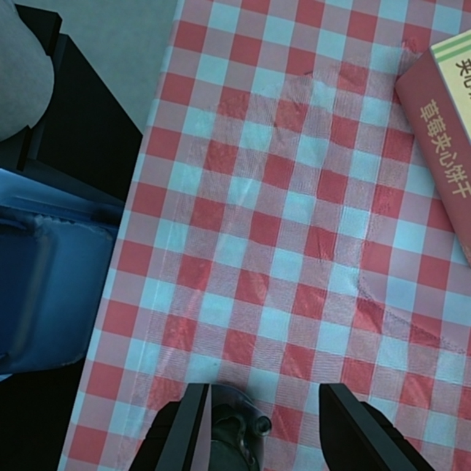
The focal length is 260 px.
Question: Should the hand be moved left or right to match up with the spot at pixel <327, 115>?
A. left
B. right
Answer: B

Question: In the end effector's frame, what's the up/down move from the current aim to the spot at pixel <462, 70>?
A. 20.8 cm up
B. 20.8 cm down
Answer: A

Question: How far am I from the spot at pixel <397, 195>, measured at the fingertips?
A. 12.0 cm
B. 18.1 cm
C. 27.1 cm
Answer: C

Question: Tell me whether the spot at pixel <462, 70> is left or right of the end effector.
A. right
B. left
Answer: A

